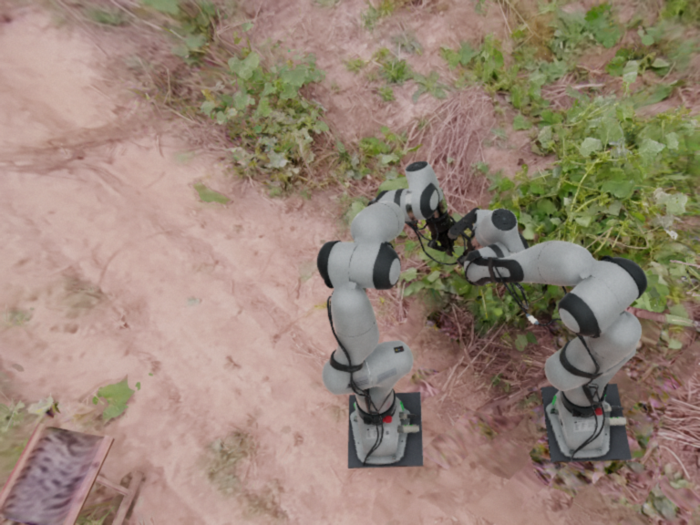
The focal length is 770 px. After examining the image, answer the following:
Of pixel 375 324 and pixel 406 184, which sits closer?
pixel 375 324

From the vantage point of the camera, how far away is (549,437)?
229.0 cm

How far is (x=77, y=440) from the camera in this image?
2333mm

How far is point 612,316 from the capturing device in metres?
1.748

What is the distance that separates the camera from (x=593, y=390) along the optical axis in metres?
2.112

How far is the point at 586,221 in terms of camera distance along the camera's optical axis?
8.465 feet

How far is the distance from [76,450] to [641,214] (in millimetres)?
1920

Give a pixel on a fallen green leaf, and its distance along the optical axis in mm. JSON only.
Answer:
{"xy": [117, 398], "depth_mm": 2697}

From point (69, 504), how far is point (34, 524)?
115 millimetres

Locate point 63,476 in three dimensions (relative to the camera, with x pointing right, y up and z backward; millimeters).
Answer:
(-845, -630, -2274)

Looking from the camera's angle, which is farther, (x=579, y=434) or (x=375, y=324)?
(x=579, y=434)

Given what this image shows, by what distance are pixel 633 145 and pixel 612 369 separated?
113.4 centimetres

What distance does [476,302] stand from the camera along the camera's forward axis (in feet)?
8.935

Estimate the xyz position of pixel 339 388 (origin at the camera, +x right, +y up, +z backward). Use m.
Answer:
(-0.028, -0.341, -2.086)

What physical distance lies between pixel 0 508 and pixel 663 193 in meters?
2.290

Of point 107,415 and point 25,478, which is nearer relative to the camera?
point 25,478

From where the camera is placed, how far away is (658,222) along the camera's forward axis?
255.5cm

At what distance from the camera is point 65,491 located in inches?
88.30
